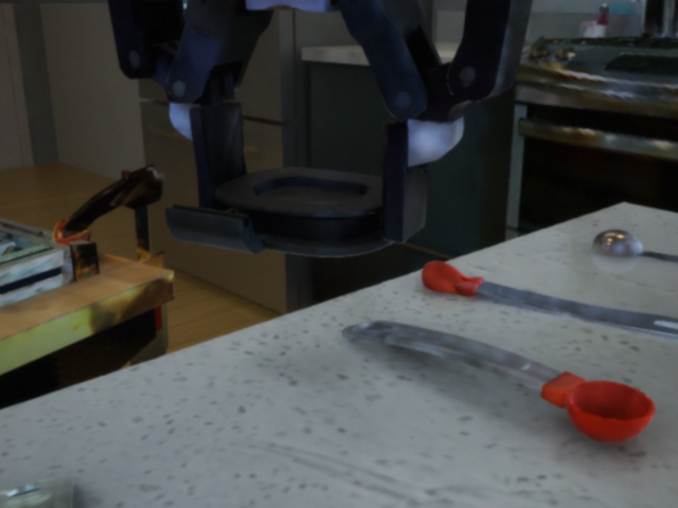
**Question:** Could you figure out which of the black round lid near (x=338, y=220) and the small steel measuring spoon near (x=602, y=245) is farther away?
**Answer:** the small steel measuring spoon

**Question:** how far away is the black round lid near (x=338, y=220) from the point at (x=393, y=385)
Report lengths in centimetres.
**Answer:** approx. 5.5 cm

**Question:** I want to know how far the point at (x=522, y=114) is from the camera. Report lengths in centimetres.
**Answer:** approx. 167.7 cm

